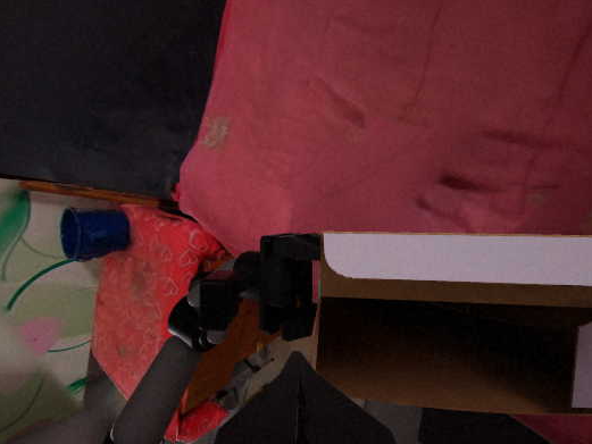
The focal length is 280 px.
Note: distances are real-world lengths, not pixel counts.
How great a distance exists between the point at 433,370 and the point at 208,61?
580 mm

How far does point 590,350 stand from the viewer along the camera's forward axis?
0.471 feet

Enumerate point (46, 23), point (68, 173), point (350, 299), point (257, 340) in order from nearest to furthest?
point (350, 299) < point (46, 23) < point (68, 173) < point (257, 340)

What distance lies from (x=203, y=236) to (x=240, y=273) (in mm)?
217

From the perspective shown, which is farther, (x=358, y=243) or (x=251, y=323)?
(x=251, y=323)

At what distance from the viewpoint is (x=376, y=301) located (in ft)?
0.891

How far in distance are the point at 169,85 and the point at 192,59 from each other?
65mm

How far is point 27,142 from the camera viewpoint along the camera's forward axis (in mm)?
447

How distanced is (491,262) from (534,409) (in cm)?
11.2

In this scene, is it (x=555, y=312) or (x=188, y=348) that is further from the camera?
(x=188, y=348)

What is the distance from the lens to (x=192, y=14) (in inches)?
19.08

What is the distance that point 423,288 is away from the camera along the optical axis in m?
0.146

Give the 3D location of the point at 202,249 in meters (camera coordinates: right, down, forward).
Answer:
(-0.161, 0.047, 0.470)

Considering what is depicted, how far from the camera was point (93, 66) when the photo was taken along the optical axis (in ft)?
1.471

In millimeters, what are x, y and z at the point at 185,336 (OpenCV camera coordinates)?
(-142, 147, 352)

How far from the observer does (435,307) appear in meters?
0.232

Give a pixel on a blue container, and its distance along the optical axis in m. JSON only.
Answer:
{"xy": [78, 228], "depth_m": 0.462}

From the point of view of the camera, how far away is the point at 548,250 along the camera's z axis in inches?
4.26
